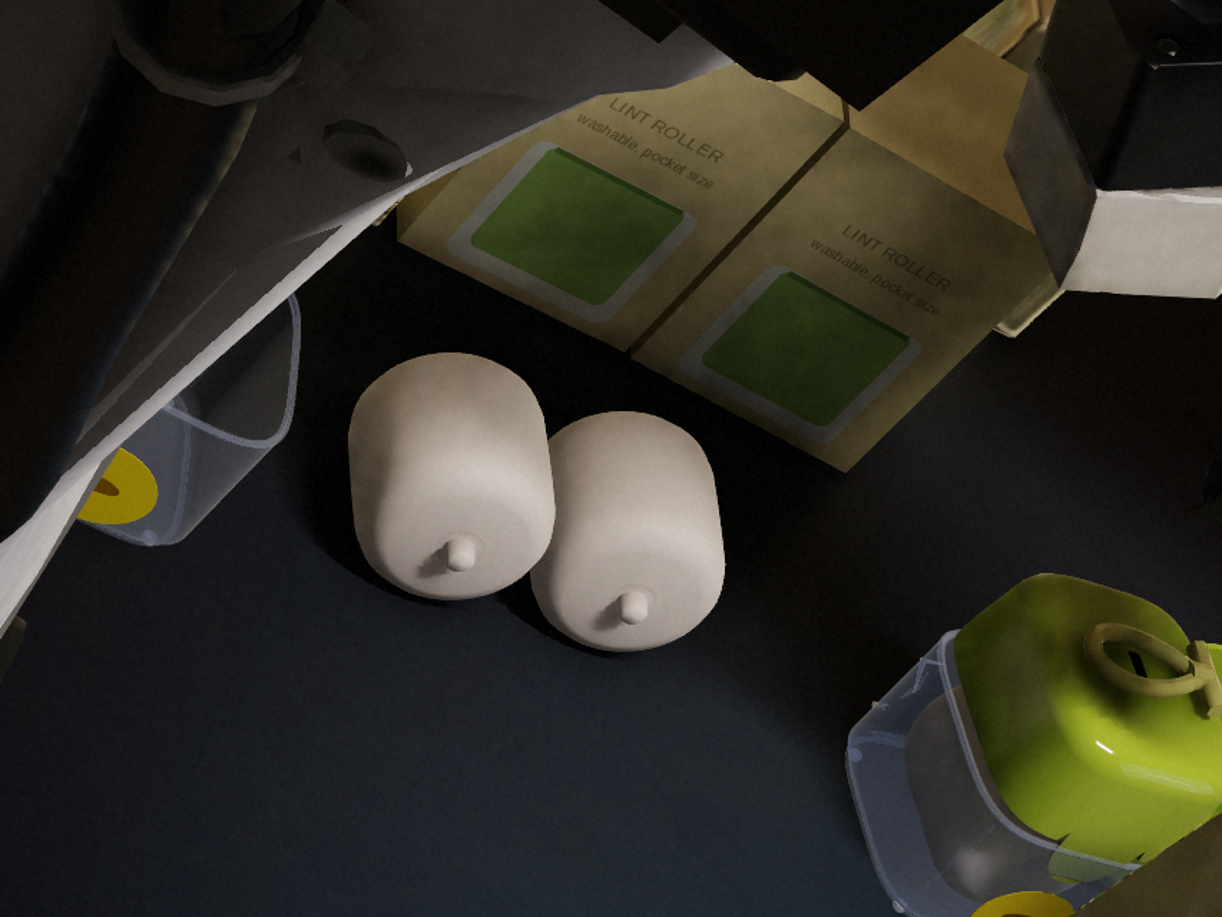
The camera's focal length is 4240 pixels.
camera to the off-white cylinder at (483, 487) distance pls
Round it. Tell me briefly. The depth is 68 cm.
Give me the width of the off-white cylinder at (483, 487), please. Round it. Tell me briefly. About 3 cm, judging by the image.
